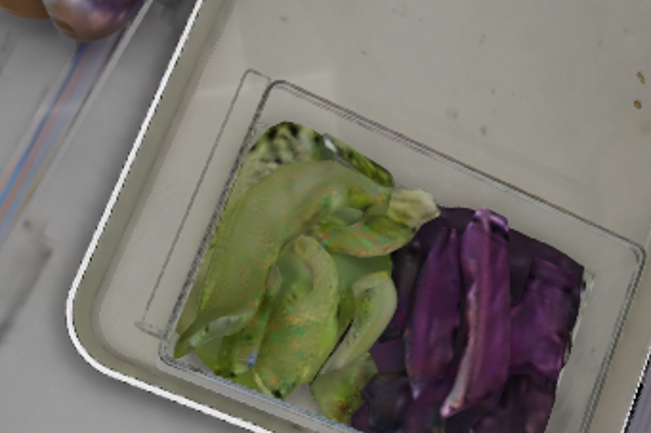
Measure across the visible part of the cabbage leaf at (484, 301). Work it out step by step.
True size ≈ 9.0 cm
Edge pixels: (471, 406), (496, 213)
Apparent size = √((496 − 471)² + (406 − 213)²) = 195 px
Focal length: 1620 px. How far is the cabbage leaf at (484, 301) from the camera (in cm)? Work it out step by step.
Distance from the camera = focal length × true size / apparent size = 1620 × 9.0 / 195 = 74.8 cm
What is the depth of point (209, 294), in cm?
70.2
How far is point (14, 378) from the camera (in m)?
0.70
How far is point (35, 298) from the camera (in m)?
0.70
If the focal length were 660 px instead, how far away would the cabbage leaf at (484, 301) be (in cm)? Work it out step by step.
Distance from the camera = focal length × true size / apparent size = 660 × 9.0 / 195 = 30.5 cm
